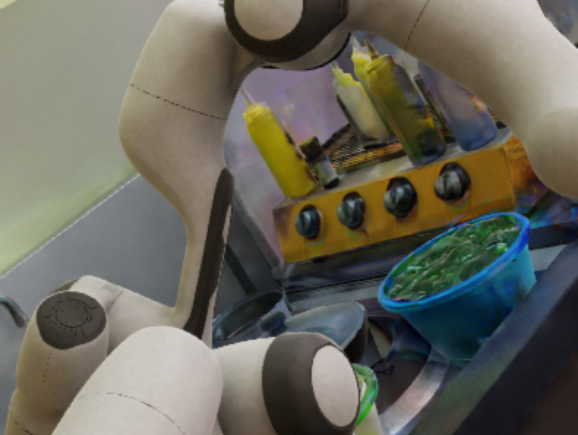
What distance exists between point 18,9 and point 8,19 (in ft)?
0.10

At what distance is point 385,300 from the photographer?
166.3 centimetres

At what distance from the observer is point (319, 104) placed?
2.45 meters

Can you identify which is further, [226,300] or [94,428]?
[226,300]

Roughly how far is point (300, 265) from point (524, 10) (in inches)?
45.20

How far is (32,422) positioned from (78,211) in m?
0.89

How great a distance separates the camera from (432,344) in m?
1.68

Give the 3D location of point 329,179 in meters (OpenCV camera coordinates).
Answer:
(0.071, -0.066, 2.065)

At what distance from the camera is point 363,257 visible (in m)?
2.06

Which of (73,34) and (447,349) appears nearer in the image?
(447,349)

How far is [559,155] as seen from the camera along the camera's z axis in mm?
1055

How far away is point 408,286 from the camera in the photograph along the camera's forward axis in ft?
5.47

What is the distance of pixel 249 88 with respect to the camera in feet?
7.68

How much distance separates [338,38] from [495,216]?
61.8 centimetres

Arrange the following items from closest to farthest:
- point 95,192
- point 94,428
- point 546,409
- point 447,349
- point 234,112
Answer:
point 94,428 < point 546,409 < point 447,349 < point 95,192 < point 234,112

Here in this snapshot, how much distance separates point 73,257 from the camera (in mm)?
1979

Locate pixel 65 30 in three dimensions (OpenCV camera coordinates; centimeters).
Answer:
(-39.7, -33.2, 209.1)
